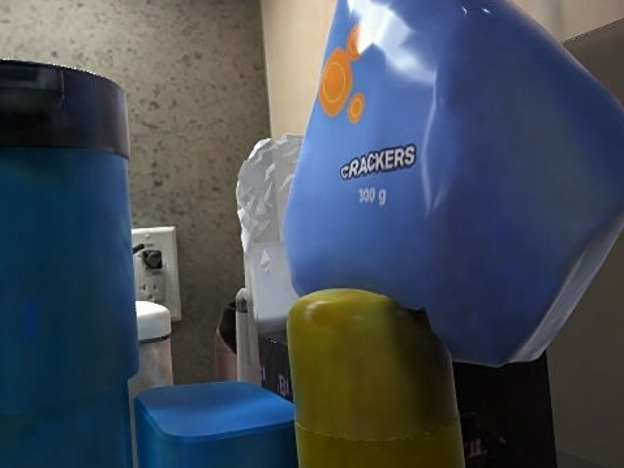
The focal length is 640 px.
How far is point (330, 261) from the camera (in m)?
0.279
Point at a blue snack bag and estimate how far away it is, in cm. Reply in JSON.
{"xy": [417, 144], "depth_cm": 23.4}
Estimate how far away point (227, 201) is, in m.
0.820
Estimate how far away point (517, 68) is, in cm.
22.3
